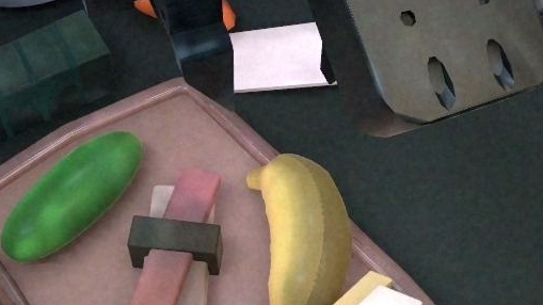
Could you estimate how far the yellow banana at column 297, row 189 is from the camera, in millimeters? Just the number.

363

Could you estimate how far the dark green box at column 79, row 61 is from the camera, in millimeters? Just the number.

433

Could you estimate how far the green cucumber at column 61, row 219 is from the camera, in millimeters? Just the number.

367

Could you estimate how far the surface at column 233, row 189 is from the camera, in millimeters? Just the number.

407

Could you estimate how far the surface at column 205, row 240 is from the camera, in millimeters? Just the number.

361

Could you estimate how far the surface at column 406, row 292 is from the camera, in millimeters? Just the number.

363

Estimate the real-world distance between the green cucumber at column 61, row 219 and the yellow banana at column 297, row 189. I need it in millimeters. Just the number.

109

How far from the camera would you say the surface at column 33, row 97 is, in millimeters? Just the number.

429

